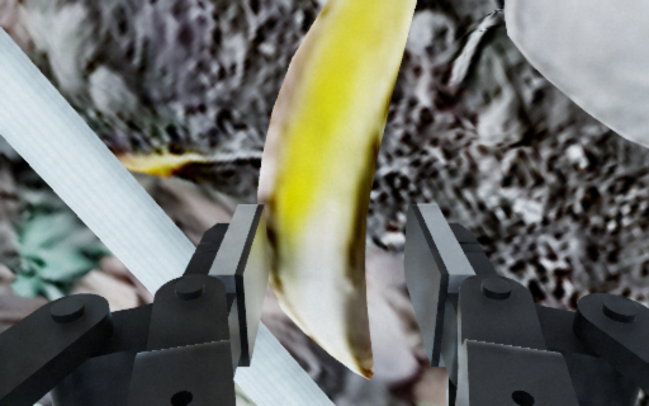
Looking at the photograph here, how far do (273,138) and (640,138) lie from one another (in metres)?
0.099

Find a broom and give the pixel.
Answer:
(32, 122)

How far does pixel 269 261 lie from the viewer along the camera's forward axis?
5.19 inches

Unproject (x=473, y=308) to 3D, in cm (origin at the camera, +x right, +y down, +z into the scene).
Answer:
(2.4, 1.7, 8.0)

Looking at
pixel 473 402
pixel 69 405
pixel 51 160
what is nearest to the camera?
pixel 473 402

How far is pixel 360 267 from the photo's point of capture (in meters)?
0.118

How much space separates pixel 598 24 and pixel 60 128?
0.567 feet

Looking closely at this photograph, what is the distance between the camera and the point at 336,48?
0.109 meters

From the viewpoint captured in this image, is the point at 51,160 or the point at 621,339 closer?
the point at 621,339

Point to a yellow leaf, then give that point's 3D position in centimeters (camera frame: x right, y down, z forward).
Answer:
(327, 104), at (0.1, -2.2, 11.1)

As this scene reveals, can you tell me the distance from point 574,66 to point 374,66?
0.220 feet

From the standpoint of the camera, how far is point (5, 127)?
17.1 cm

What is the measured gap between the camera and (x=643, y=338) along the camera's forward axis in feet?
0.241

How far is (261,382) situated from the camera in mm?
206

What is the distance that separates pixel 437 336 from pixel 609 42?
0.088 m

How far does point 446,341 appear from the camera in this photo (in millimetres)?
94

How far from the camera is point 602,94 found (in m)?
0.132

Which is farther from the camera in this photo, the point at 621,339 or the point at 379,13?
the point at 379,13

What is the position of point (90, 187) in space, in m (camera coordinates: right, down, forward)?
(-0.085, -0.006, 0.178)
